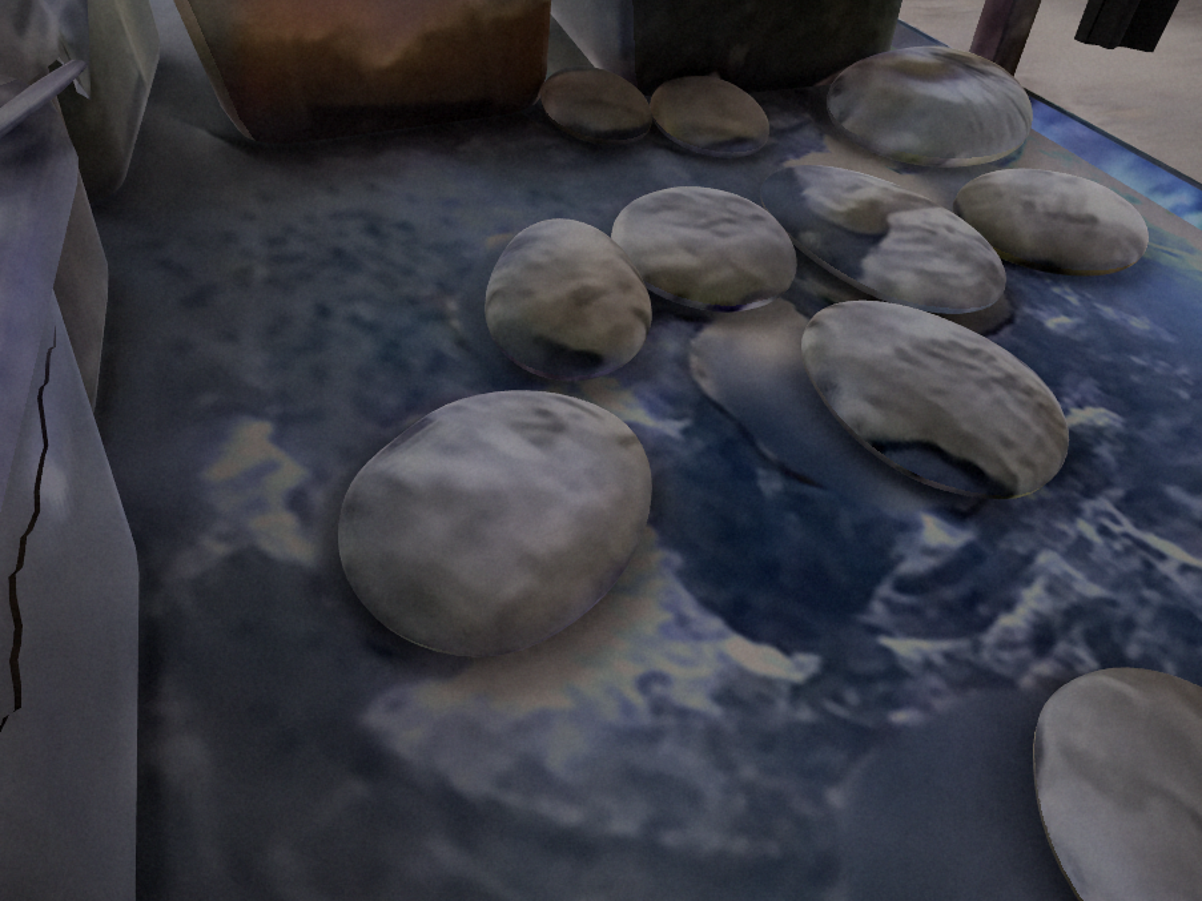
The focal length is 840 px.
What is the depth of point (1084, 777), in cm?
20.0
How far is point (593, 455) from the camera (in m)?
0.258
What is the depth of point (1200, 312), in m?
0.377
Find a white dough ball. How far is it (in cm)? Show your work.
Position in the image: (1082, 234)
Endpoints: (953, 202), (1148, 241)
Apparent size = √((1148 - 953)² + (241 - 202)²) = 199 px
Physical size ≈ 9.0 cm
Depth = focal length × physical size / apparent size = 840 × 9.0 / 199 = 38.0 cm
